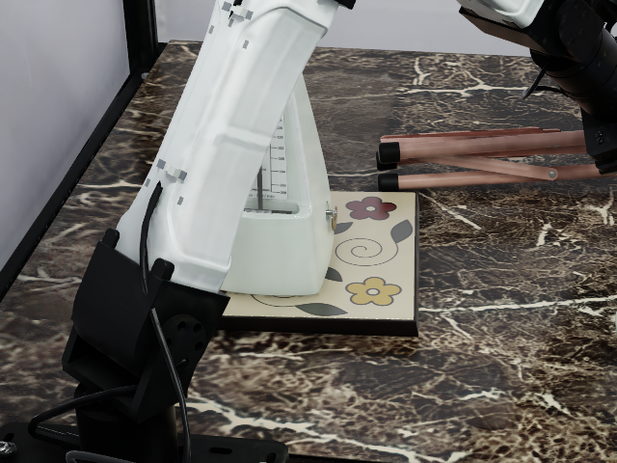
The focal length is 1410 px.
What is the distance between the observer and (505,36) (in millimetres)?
1046

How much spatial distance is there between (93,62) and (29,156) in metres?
0.219

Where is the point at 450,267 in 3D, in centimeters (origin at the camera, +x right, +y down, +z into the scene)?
(11.7, 3.0, 115.8)

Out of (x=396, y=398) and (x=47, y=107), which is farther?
(x=47, y=107)

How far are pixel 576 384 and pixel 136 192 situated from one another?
46.3 centimetres

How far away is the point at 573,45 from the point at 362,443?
1.084 ft

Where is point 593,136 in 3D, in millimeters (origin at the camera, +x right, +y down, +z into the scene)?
(236, -79, 1166)

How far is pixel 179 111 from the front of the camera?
865 millimetres

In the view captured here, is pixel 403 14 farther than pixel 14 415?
Yes

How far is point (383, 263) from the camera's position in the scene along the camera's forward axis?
113.2cm

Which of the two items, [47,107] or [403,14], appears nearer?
[47,107]

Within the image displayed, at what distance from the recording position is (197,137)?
2.787 ft

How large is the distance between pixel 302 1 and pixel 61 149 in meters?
0.612

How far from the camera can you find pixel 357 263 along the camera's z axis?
1.133 m

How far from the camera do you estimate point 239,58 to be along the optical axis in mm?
842

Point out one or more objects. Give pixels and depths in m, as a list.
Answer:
- floral tile (356,273): 1.120 m
- white metronome (290,250): 1.078 m
- pink music stand (471,152): 1.244 m

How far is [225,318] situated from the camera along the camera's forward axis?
1075mm

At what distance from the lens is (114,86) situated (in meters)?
1.573
